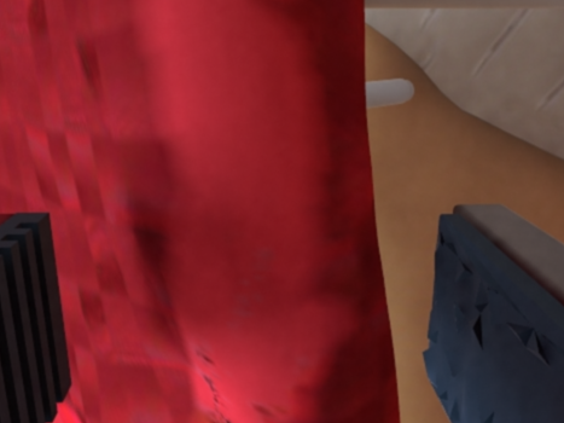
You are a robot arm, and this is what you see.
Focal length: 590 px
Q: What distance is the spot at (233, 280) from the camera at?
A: 0.076 meters
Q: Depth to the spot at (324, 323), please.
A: 0.077 meters
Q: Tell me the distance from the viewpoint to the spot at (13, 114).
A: 0.098 meters
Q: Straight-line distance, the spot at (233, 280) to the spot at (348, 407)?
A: 0.023 meters
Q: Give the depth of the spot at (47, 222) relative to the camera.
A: 0.068 meters
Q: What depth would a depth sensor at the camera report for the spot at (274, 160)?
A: 0.072 meters
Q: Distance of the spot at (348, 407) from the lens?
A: 0.079 meters
